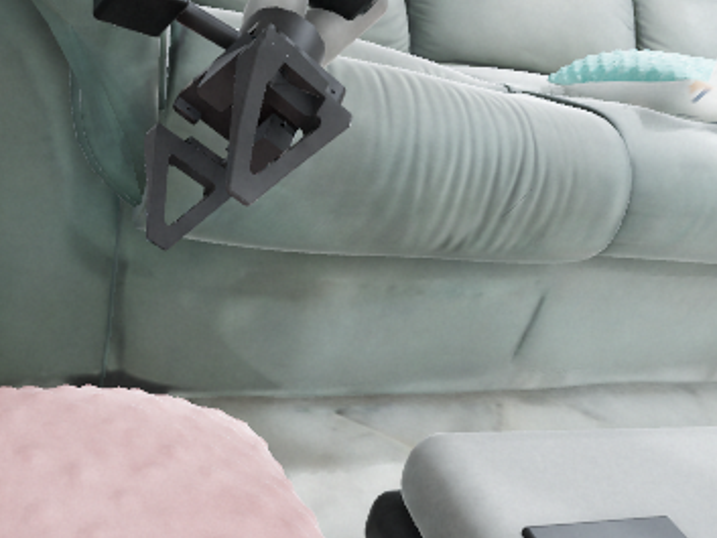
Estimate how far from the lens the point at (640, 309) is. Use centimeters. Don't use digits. One hundred thirteen centimetres
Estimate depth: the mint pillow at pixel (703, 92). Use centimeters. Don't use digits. Ninety-six centimetres
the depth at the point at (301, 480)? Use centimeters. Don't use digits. Eighty-seven centimetres
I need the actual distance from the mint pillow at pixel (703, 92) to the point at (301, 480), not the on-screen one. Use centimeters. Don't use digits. Sixty-nine centimetres
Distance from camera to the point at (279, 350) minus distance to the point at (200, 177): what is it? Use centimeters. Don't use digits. Forty-three centimetres
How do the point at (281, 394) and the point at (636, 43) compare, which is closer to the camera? The point at (281, 394)
